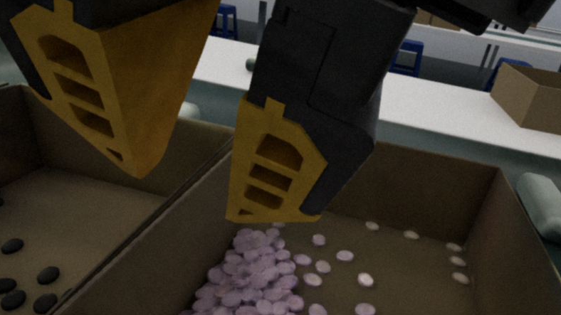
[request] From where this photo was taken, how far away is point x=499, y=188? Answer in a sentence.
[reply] I'd say 240 mm.
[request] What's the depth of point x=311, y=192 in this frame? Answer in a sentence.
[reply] It's 88 mm away.
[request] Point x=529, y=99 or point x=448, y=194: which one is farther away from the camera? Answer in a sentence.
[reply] Point x=529, y=99 lies farther out.
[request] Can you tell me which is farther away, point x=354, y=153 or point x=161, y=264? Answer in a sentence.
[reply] Point x=161, y=264 is the more distant one.
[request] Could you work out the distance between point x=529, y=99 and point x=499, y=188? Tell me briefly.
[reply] Estimated: 447 mm.
